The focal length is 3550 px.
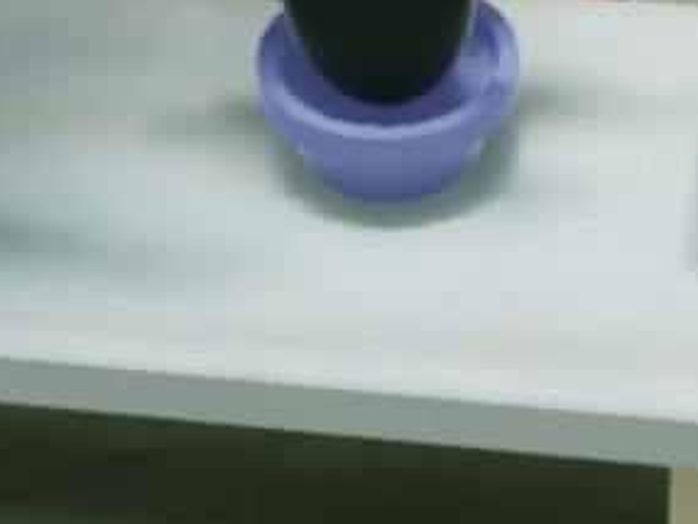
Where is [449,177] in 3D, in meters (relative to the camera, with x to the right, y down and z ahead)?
(0.010, -0.009, 0.364)

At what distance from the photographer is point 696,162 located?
14.47 inches

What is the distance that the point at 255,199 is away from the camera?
366 millimetres

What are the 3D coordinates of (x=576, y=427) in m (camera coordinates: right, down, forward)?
(0.022, 0.016, 0.343)

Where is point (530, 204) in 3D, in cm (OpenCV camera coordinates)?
(1.9, -0.6, 36.4)

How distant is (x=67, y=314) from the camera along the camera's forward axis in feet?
1.162

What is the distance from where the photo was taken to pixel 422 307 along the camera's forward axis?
1.158ft

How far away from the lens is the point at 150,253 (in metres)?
0.360

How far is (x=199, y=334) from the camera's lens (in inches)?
13.83

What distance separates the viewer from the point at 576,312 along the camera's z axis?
351mm

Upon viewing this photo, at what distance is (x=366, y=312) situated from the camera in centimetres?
35.3

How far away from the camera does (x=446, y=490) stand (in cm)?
56.6

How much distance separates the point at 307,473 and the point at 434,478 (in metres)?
0.020
